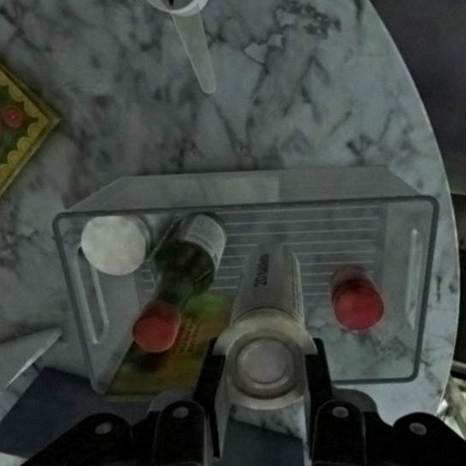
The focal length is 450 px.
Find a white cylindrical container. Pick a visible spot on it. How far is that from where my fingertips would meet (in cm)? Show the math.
Where the fingertips would meet: pixel (266, 360), depth ≈ 16.2 cm
White cylindrical container: pixel (274, 260), depth ≈ 19.6 cm
Forward = object depth − fingertip depth = 19.6 − 16.2 = 3.4 cm
Right of the fingertips ≈ 0.2 cm
Down from the fingertips ≈ -3.7 cm
Straight-line distance = √(forward² + right² + down²) = √(3.4² + 0.2² + (-3.7)²) = 5.0 cm
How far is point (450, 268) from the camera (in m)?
0.44
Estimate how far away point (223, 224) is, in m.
0.41
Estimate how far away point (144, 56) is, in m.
0.36
